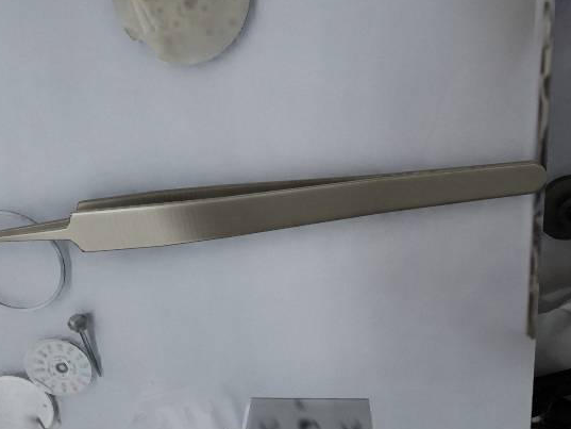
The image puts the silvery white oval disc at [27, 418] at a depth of 158 mm.
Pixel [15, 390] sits 155 mm from the camera.
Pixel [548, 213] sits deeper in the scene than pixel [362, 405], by 202 mm.
